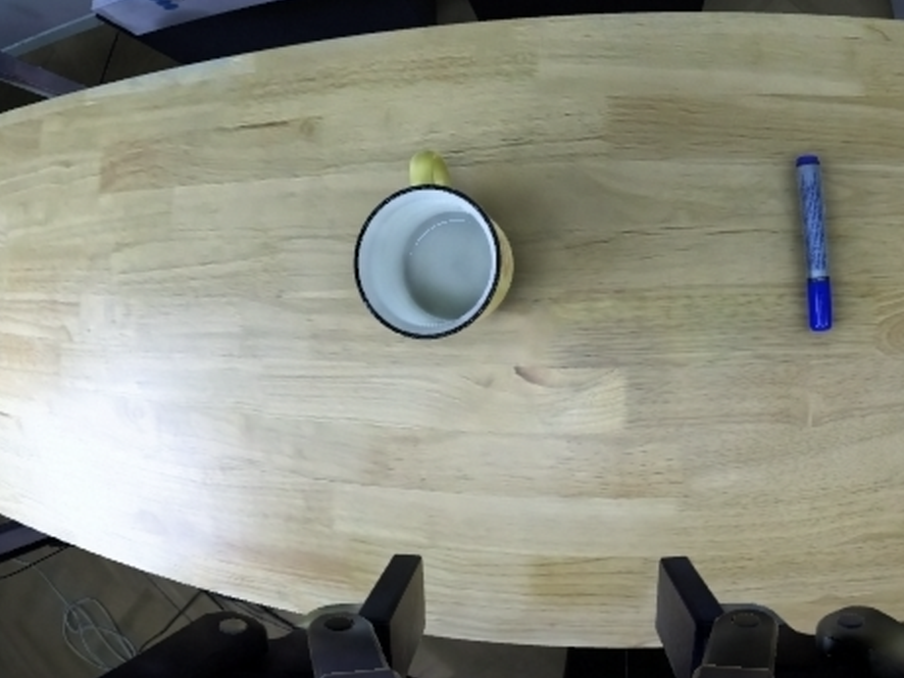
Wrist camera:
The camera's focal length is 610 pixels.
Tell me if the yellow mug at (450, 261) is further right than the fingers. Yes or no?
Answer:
no
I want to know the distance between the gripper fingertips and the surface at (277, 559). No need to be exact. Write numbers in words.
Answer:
forty-four centimetres
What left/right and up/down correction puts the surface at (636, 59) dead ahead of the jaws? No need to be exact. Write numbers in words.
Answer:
eight centimetres right / twenty-six centimetres up
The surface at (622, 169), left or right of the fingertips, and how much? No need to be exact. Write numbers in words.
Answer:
seven centimetres right
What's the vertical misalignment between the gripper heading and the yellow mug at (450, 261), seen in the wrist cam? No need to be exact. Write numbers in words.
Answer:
eleven centimetres up
